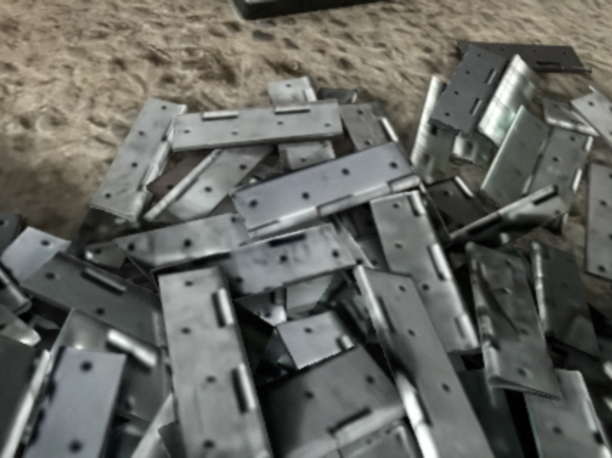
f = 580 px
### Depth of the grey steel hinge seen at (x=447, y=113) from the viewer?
The range from the camera to the grey steel hinge seen at (x=447, y=113) is 493 mm.

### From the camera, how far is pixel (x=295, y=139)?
The distance from the camera to pixel (x=295, y=139) comes out to 416 mm.

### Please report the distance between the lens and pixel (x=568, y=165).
From the look of it, pixel (x=568, y=165) is 487 mm from the camera.

